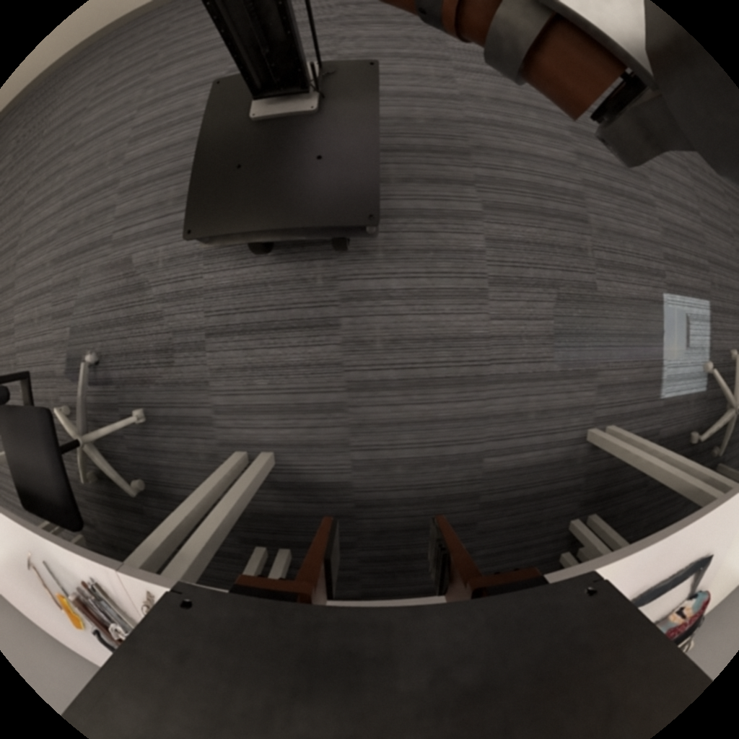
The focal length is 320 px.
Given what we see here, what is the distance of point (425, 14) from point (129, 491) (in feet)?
5.17

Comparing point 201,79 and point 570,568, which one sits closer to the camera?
point 570,568

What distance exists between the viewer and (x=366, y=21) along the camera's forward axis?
0.85m

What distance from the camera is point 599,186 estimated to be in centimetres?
96.0

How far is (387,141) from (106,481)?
1944mm

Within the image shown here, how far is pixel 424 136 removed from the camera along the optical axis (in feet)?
3.12

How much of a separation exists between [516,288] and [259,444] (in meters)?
1.08

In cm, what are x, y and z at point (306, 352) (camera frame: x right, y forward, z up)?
(-21.1, 105.2, 5.7)

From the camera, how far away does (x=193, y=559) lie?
488 mm

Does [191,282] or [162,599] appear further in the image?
[191,282]

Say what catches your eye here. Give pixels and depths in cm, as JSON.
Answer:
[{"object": "metal drawer slide rails", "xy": [102, 597], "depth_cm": 33.9}]

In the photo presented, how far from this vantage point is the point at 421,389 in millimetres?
1067

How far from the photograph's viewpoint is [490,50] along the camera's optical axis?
0.07 meters

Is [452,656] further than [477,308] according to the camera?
No

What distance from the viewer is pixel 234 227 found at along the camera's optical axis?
62.7 cm

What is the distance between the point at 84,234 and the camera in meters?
0.98

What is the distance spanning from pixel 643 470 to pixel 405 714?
1.17 meters

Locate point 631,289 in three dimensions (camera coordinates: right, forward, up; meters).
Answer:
(1.121, 1.015, 0.344)
